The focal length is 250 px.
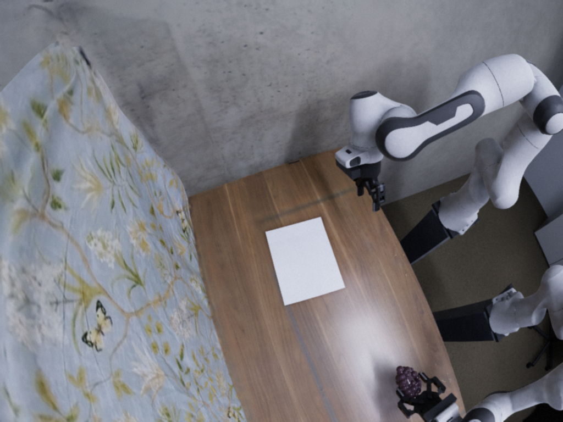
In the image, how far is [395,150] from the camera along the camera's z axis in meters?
0.45

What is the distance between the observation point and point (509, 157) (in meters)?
0.47

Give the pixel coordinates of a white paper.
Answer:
(290, 261)

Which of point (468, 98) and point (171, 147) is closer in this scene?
point (468, 98)

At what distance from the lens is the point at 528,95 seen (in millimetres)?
302

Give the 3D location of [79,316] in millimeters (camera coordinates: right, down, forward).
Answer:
(-292, 152, 246)

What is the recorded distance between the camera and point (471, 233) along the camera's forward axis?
5.554ft

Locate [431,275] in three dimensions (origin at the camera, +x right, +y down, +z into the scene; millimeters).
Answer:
(1148, 489, 1587)

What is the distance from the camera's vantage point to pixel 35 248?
203 mm

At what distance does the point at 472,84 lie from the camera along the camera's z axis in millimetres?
337

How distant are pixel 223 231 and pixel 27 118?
2.543 feet

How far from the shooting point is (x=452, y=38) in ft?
2.07

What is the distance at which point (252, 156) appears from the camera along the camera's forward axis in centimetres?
96.8

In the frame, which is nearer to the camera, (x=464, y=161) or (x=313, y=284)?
(x=313, y=284)

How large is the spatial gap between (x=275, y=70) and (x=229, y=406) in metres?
1.03

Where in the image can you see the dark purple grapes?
[406,373]

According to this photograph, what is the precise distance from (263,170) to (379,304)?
2.370 ft

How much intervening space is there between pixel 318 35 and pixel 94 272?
78.8 centimetres
